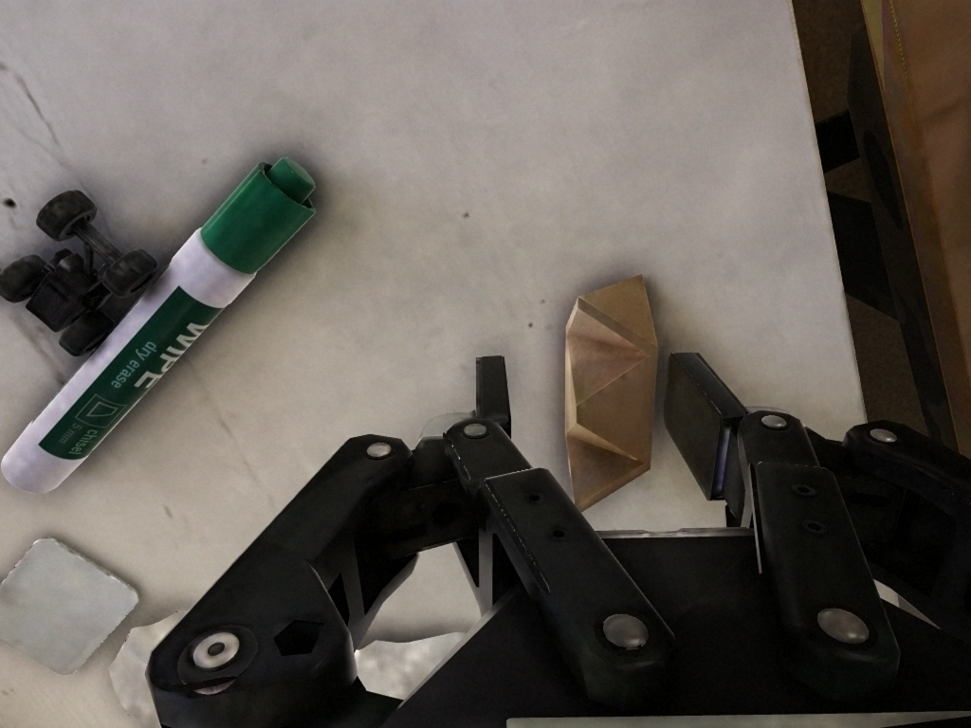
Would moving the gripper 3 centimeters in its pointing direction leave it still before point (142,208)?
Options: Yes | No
No

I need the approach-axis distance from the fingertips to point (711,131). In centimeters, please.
1.7 centimeters

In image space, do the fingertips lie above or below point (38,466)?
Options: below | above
above

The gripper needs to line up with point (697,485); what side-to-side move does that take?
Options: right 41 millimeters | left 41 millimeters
right 41 millimeters

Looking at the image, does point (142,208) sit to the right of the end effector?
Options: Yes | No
No

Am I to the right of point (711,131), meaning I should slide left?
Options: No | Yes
No

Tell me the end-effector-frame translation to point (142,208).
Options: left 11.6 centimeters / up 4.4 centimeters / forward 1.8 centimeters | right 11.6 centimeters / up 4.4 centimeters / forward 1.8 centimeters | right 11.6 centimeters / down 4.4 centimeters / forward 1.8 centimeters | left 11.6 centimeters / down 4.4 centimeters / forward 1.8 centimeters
left 11.6 centimeters / up 4.4 centimeters / forward 1.8 centimeters

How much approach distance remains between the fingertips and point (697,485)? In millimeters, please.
14 millimeters

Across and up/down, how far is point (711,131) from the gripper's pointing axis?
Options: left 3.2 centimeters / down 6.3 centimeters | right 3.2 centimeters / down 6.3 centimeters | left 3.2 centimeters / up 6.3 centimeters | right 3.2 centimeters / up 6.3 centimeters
right 3.2 centimeters / up 6.3 centimeters

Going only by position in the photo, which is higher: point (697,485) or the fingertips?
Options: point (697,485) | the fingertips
the fingertips

